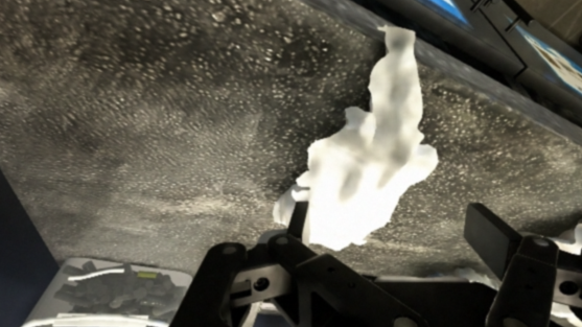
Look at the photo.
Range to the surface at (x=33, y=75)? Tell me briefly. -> Estimated at 7.2 inches.
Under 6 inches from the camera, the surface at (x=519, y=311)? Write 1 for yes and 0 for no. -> 1
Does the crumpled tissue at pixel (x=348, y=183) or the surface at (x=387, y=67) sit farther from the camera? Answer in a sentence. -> The farther one is the crumpled tissue at pixel (x=348, y=183).
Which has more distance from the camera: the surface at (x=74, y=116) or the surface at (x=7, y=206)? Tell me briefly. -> Looks like the surface at (x=7, y=206).
